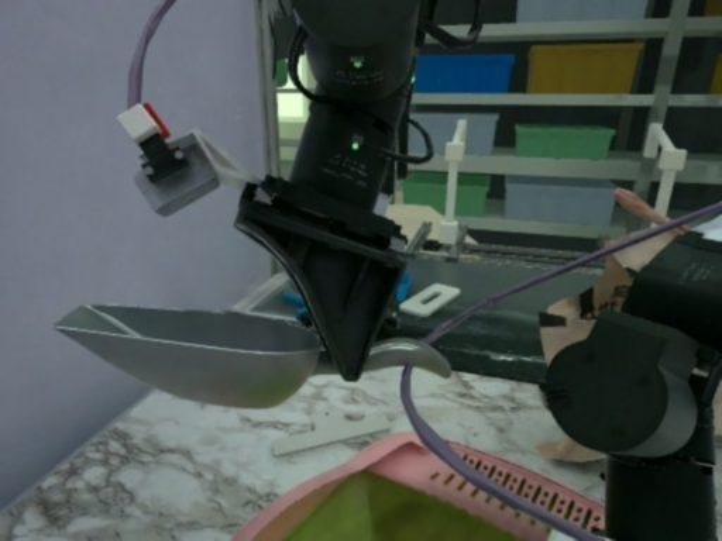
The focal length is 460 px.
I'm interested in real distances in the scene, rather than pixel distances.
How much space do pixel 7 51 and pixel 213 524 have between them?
52.8 cm

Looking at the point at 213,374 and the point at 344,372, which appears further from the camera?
the point at 344,372

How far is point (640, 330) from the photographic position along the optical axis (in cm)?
22.9

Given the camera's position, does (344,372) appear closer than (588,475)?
Yes

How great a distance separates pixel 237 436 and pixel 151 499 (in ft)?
0.39

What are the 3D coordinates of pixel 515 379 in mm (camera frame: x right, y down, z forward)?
(236, 167, 710)

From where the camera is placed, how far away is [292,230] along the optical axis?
0.26 metres

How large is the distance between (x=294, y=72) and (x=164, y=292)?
2.009ft

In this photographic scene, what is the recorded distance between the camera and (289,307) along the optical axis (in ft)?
3.10

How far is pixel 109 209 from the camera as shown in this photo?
2.063 ft

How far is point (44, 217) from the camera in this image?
1.769 feet

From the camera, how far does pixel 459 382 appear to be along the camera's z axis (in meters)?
0.70

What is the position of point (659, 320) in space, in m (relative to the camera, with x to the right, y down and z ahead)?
(0.188, 0.032, 0.293)

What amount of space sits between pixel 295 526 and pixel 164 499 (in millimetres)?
206

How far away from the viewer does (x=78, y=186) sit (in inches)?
22.78

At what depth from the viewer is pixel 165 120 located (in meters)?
0.72

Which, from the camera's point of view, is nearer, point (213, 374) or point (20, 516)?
point (213, 374)
